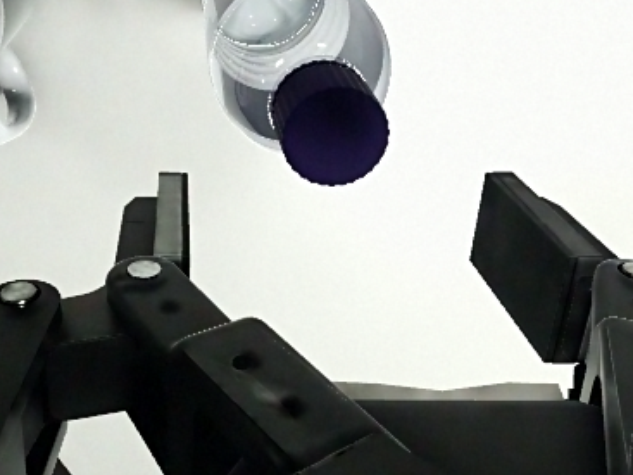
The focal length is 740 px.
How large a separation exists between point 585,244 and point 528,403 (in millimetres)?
49

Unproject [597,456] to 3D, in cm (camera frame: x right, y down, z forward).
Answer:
(3.1, 2.4, 9.3)

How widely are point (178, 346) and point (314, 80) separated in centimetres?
12.0

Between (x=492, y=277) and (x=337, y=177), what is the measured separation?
0.06m

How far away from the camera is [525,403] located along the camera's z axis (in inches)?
3.92

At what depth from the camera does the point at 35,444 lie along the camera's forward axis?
0.11 metres

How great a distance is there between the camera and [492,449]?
0.300 ft

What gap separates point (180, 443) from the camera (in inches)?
3.91

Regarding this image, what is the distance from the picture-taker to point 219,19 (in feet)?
0.81

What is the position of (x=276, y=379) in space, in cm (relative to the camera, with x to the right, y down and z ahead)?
(-0.5, 1.6, 8.8)

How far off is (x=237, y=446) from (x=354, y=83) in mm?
132

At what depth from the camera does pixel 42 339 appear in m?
0.10

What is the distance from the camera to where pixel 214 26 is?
0.25 metres

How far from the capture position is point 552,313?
141mm

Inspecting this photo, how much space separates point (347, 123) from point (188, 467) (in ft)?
0.39

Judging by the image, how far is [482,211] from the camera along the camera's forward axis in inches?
6.63

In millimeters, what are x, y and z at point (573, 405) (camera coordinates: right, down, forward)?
(31, 20, 100)
